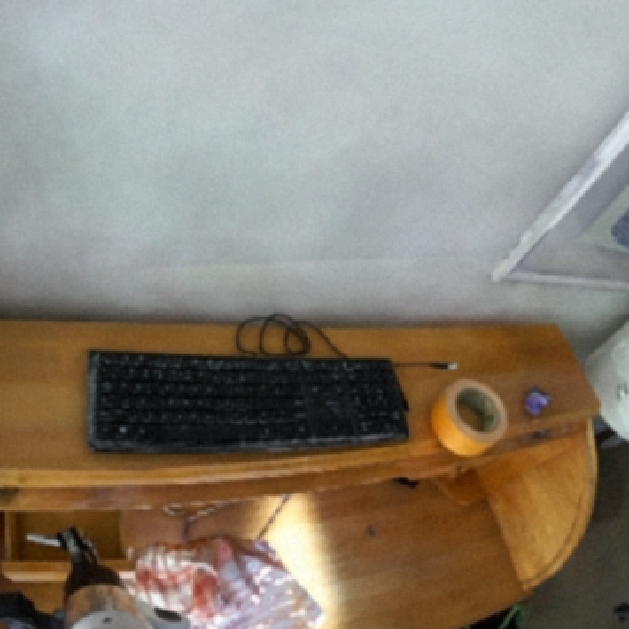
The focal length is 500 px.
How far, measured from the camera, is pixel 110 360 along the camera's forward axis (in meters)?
0.615

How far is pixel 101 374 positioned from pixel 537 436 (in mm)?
767

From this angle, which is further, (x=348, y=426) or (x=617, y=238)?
(x=617, y=238)

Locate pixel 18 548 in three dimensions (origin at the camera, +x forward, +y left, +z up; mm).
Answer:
(645, 477, -373)

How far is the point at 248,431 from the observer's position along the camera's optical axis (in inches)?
24.78

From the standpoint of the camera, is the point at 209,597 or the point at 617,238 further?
the point at 617,238

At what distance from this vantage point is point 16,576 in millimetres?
578

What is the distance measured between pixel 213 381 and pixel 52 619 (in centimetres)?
36.2

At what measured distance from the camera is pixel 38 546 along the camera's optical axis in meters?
0.660

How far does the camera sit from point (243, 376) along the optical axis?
66.9 centimetres

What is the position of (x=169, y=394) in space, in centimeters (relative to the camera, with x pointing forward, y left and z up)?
(61.8, 18.6, -10.2)

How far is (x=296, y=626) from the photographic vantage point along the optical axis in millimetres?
857

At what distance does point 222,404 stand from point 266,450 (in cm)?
8.2

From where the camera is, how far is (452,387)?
2.469ft

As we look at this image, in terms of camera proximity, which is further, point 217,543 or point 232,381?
point 217,543

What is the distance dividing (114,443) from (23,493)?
145 mm

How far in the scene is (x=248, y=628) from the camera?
2.711 ft
